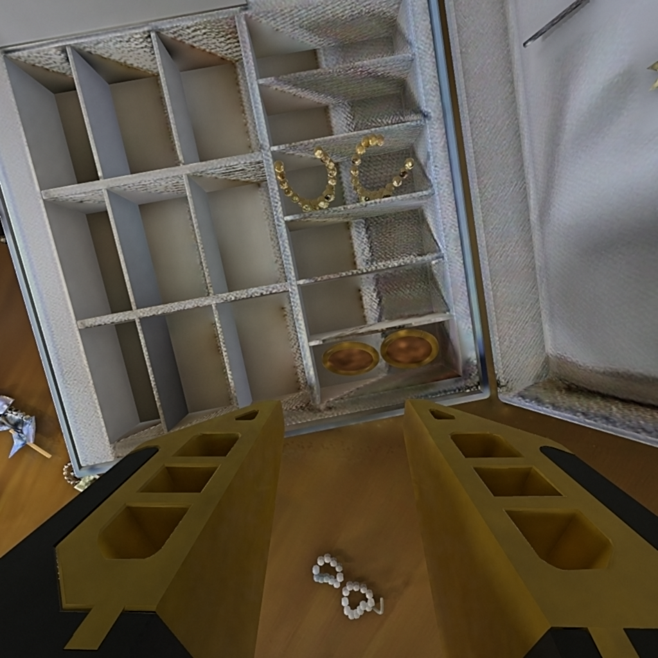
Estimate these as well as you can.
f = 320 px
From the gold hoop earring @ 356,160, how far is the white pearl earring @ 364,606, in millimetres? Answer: Approximately 241 millimetres
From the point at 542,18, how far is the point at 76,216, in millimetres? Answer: Approximately 182 millimetres
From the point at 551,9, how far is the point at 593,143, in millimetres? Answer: Approximately 45 millimetres
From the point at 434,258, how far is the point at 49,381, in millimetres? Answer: Approximately 156 millimetres
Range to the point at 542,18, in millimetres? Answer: Approximately 101 millimetres
